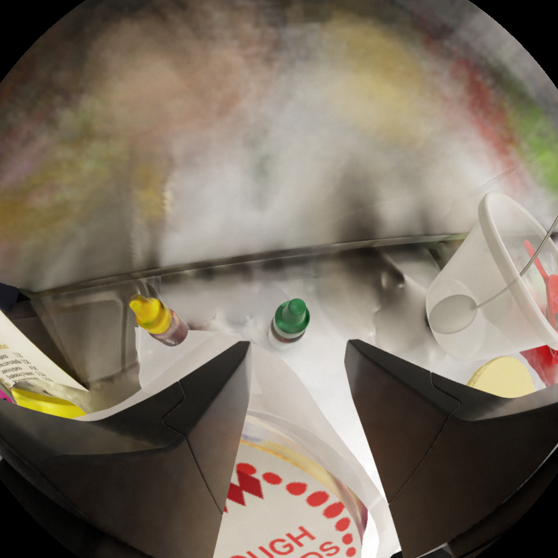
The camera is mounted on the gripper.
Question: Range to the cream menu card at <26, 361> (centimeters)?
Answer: 11.4 cm

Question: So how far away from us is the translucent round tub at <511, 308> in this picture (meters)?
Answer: 0.085 m

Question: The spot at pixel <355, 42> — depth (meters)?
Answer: 0.038 m

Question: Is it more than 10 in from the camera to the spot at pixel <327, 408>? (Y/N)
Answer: N

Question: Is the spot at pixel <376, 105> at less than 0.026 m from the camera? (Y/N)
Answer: N

